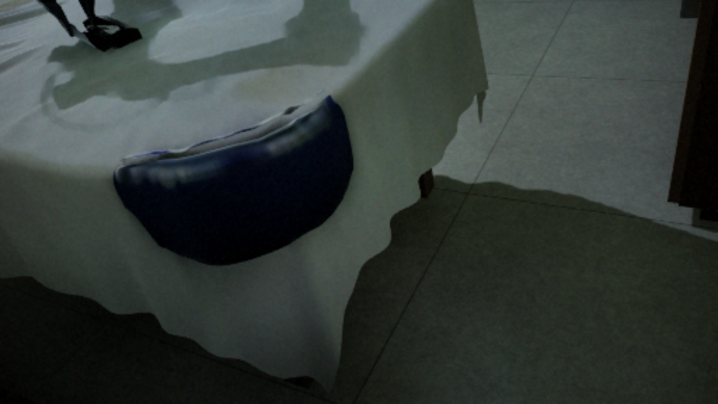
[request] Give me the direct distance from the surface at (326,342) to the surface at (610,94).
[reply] around 116 centimetres
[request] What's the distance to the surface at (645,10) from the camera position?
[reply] around 196 centimetres
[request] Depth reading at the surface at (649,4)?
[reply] around 199 centimetres
